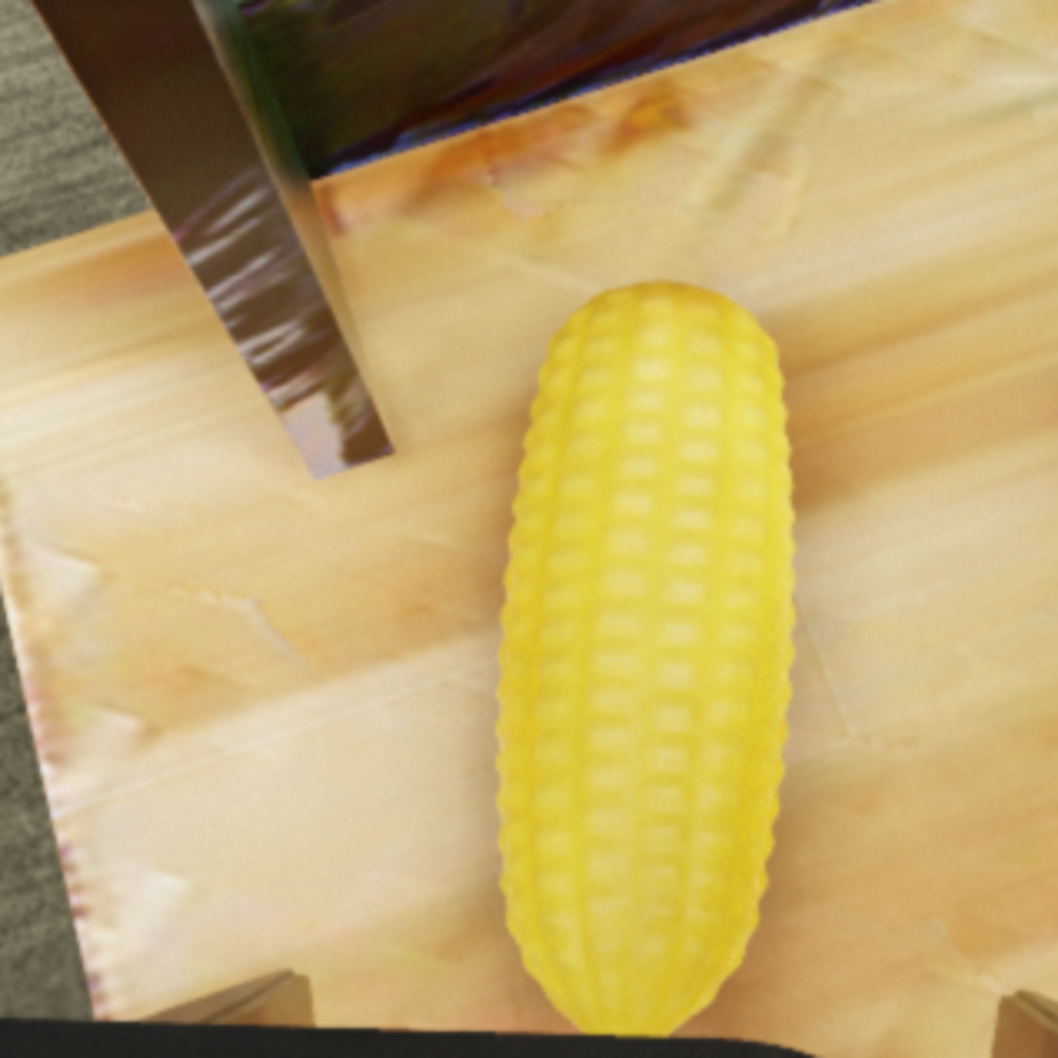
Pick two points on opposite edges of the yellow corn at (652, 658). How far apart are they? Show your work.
Actual size ~ 3.5 cm
Endpoints: (499, 646), (788, 670)
Size in pixels = sqrt((788 - 499)**2 + (670 - 646)**2) = 290 px
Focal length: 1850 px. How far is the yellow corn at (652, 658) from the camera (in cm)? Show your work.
Depth = focal length * actual size / size in pixels = 1850 * 3.5 / 290 = 22.3 cm
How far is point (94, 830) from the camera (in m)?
0.24
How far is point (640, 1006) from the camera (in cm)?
20.5
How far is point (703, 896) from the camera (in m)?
0.21
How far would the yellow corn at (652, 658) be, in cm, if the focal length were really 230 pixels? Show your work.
Depth = focal length * actual size / size in pixels = 230 * 3.5 / 290 = 2.8 cm
